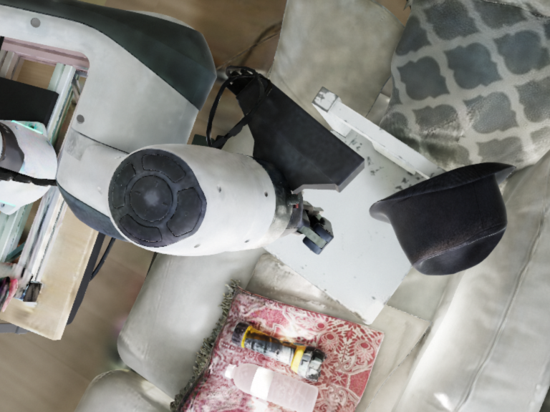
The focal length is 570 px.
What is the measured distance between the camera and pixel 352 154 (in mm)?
526

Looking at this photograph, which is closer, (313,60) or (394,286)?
(394,286)

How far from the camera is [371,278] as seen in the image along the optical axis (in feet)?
3.477

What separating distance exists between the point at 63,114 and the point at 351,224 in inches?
24.29

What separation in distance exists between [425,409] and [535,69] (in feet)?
2.102

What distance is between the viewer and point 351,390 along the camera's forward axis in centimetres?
120.0

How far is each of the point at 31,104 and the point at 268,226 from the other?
2.667ft

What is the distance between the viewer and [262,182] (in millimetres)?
485

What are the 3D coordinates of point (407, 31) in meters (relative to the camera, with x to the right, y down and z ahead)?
(0.261, -0.344, 1.143)

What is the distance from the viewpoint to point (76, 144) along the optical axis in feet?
1.487

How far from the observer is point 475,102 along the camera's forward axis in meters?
1.105

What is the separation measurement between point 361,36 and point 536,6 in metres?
0.325

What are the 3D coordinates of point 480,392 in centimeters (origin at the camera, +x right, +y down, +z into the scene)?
(32.3, 29.3, 91.9)

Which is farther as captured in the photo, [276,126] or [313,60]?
[313,60]

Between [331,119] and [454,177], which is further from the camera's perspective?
[331,119]

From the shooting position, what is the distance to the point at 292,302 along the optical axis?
49.42 inches

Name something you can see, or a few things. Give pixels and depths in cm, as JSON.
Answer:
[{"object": "black hat", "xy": [470, 199], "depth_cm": 78.3}, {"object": "plastic bottle", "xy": [273, 392], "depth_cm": 118.5}]

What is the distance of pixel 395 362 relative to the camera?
1.224 metres
